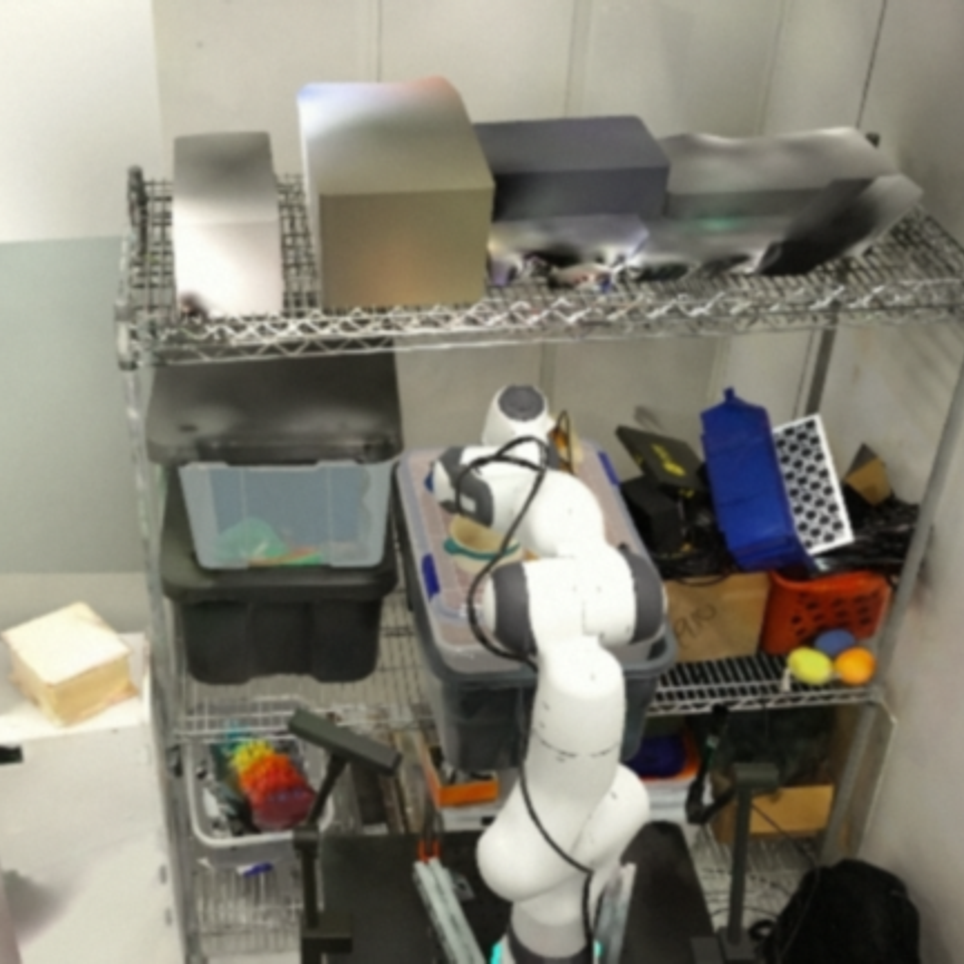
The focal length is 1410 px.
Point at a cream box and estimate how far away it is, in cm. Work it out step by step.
Location: (61, 654)
Opposite edges: (50, 614), (92, 713)
Apparent span = √((92 − 50)² + (713 − 614)²) = 108 px
Actual span ≈ 19.4 cm
Depth = focal length × actual span / apparent span = 1410 × 19.4 / 108 = 253.3 cm
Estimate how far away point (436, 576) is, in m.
2.394
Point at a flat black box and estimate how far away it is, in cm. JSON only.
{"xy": [654, 458], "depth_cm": 279.1}
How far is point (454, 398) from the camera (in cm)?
351.4
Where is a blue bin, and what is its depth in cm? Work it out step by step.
Location: (766, 534)
Opposite edges: (721, 404), (775, 568)
Apparent span = √((775 − 721)² + (568 − 404)²) = 173 px
Actual span ≈ 33.7 cm
Depth = focal length × actual span / apparent span = 1410 × 33.7 / 173 = 274.7 cm
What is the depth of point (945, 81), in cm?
240.0
